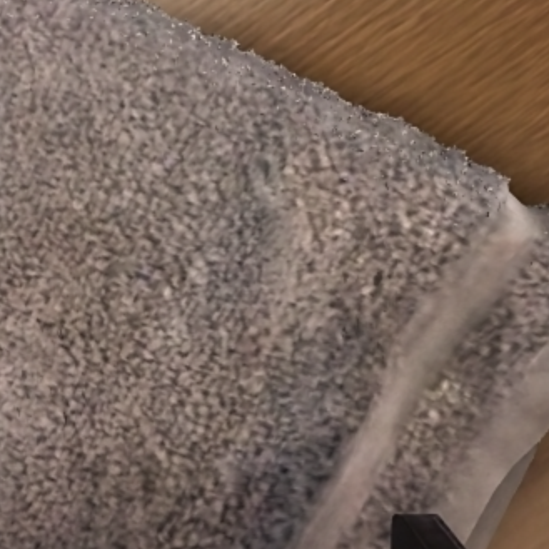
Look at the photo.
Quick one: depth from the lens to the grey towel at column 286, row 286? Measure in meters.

In this image, the depth of the grey towel at column 286, row 286 is roughly 0.143 m.

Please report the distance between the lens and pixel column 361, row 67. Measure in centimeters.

The camera is separated from pixel column 361, row 67 by 16.1 cm.

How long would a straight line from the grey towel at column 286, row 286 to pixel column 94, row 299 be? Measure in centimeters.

The Euclidean distance from the grey towel at column 286, row 286 to pixel column 94, row 299 measures 4.6 cm.

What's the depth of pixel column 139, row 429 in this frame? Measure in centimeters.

Pixel column 139, row 429 appears at a camera distance of 14.1 cm.

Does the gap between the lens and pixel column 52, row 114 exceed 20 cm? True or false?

False

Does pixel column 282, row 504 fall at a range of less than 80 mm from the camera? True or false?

False

